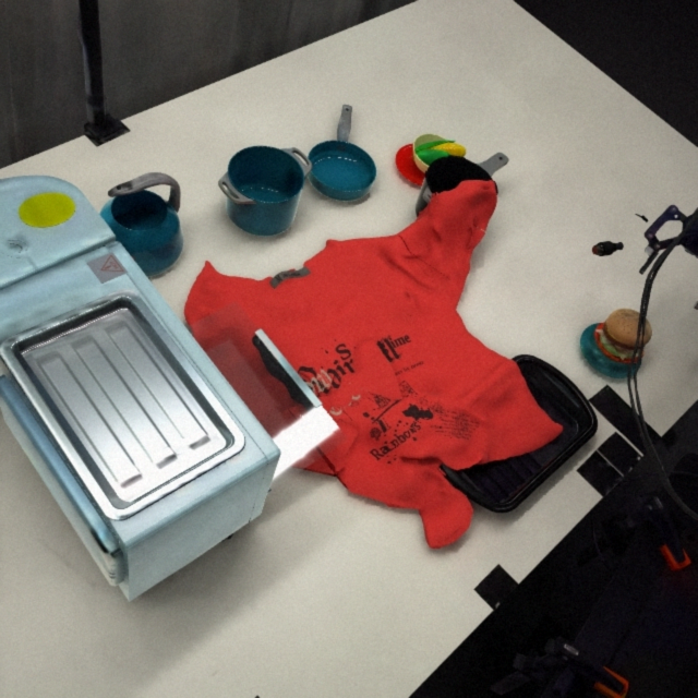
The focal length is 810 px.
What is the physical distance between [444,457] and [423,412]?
6.8 centimetres

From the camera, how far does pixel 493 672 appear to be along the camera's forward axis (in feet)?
5.706

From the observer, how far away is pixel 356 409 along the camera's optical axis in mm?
1079

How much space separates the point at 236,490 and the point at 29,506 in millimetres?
287

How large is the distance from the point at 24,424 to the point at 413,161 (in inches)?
32.26

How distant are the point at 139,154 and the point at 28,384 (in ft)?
1.908

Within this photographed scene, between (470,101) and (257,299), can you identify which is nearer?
(257,299)

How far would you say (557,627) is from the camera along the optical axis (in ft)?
5.690

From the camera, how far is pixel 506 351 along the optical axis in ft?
3.956

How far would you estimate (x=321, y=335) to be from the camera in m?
1.143

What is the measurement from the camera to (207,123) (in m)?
1.331

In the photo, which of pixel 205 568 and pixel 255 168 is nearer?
pixel 205 568

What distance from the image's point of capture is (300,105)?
1.403 m

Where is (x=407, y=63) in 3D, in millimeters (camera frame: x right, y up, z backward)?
(110, 538, -1527)

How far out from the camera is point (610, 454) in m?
1.145

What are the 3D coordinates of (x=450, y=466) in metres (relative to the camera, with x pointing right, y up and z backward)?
(0.131, -0.151, -1.041)
